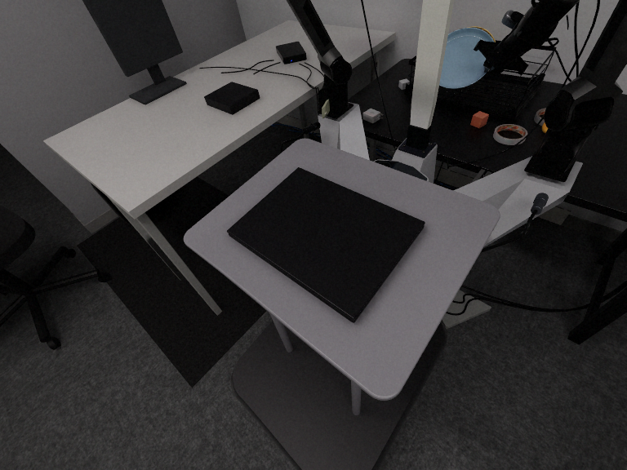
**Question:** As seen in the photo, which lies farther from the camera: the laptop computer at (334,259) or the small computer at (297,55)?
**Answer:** small computer

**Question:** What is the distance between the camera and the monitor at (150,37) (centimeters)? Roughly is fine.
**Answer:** 123

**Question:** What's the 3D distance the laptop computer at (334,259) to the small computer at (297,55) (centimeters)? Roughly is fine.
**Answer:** 116

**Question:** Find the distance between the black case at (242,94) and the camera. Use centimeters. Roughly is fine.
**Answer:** 112

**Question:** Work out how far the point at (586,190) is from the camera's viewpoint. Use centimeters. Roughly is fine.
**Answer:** 78

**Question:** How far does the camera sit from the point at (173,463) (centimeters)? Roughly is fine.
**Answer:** 108

